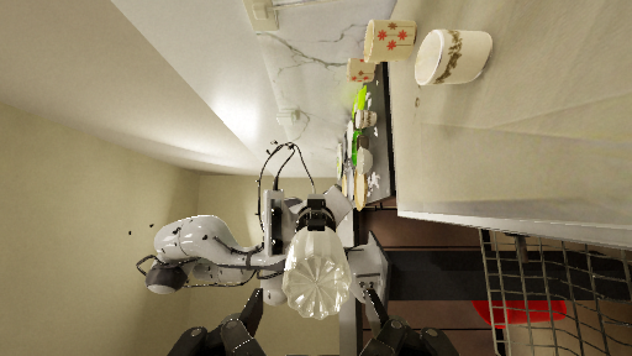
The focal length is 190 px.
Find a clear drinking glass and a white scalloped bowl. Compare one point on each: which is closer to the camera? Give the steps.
Clear drinking glass: pixel (319, 251), depth ≈ 17.8 cm
White scalloped bowl: pixel (367, 161), depth ≈ 72.7 cm
Depths: 17.8 < 72.7
Closer to the camera: clear drinking glass
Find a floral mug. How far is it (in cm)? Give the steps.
Location: (386, 45)
Edge pixels: (364, 42), (415, 42)
Size in the image = 415 − 364 = 51 px
Physical size ≈ 12.6 cm
Depth = focal length × physical size ÷ size in the image = 190 × 12.6 ÷ 51 = 46.9 cm
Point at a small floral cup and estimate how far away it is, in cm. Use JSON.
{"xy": [441, 53], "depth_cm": 24.2}
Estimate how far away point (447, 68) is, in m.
0.251
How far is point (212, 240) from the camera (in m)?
0.493
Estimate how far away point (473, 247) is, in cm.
117.7
